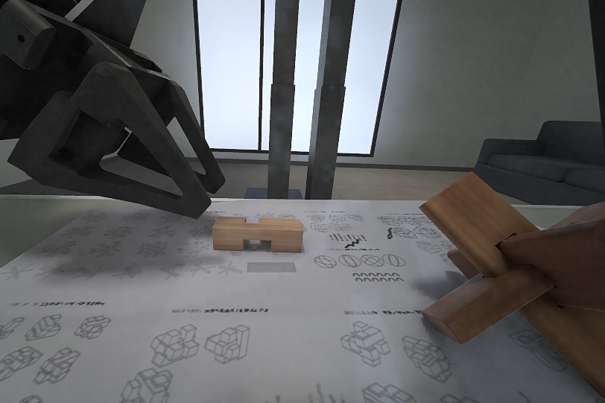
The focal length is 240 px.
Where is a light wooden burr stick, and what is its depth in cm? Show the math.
Location: (229, 233)
Edges: (212, 233), (302, 236)
Apparent size = √((302 − 212)² + (236 − 233)²) = 90 px
True size ≈ 6.1 cm
Distance from the camera = focal length × true size / apparent size = 240 × 6.1 / 90 = 16.3 cm
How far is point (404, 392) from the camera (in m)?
0.084
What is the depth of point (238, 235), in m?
0.161
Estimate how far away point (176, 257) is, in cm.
15.6
